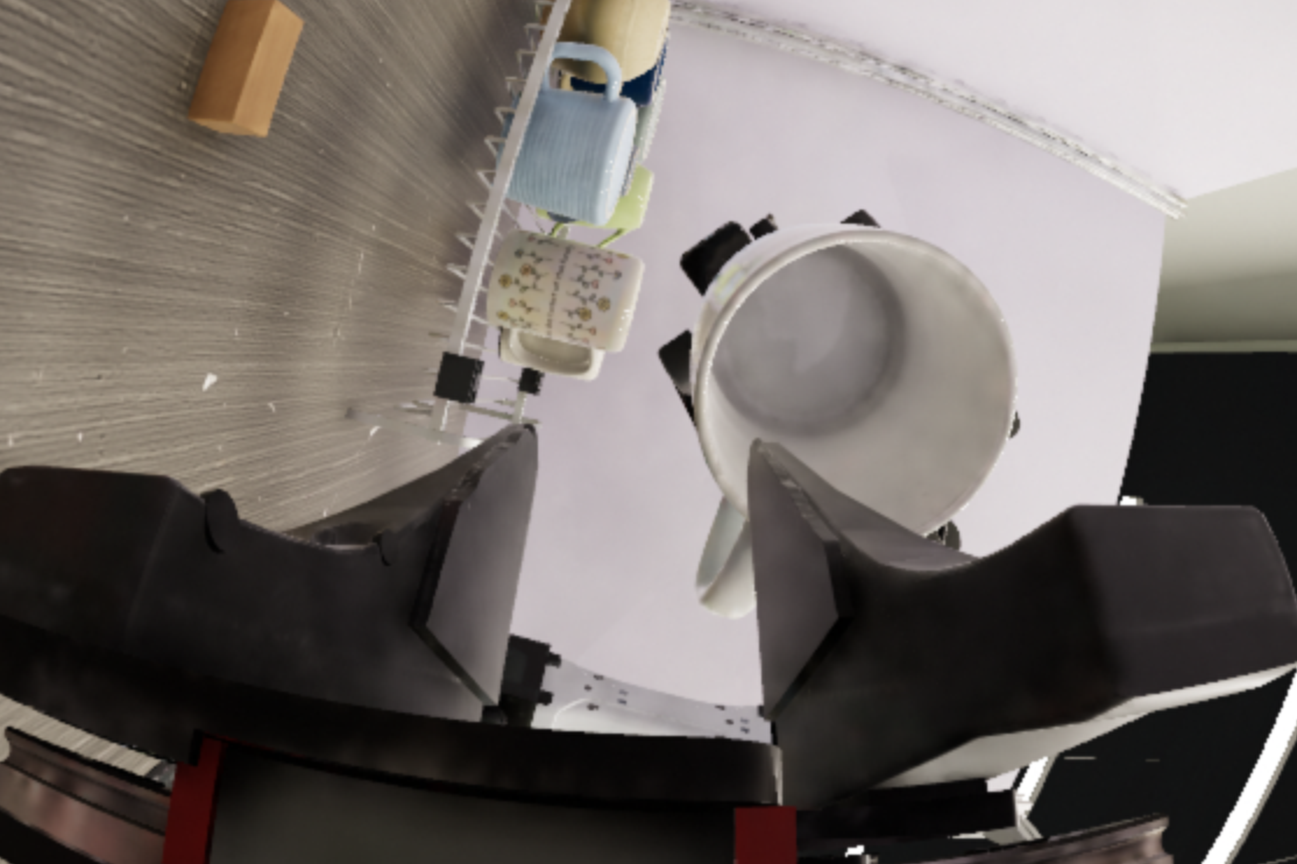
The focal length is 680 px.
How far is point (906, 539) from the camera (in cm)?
8.6
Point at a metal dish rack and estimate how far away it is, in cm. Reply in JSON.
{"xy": [457, 390], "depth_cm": 42.4}
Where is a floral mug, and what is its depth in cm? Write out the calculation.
Position in the image: (532, 301)
Opposite edges: (489, 288), (630, 324)
Span in pixels = √((630 - 489)² + (324 - 288)²) = 146 px
True span ≈ 12.1 cm
Depth = focal length · true span / span in pixels = 680 · 12.1 / 146 = 56.4 cm
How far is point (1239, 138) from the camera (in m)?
0.57
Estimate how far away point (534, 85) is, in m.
0.42
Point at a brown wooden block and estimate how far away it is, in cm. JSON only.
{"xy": [238, 43], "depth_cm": 18.5}
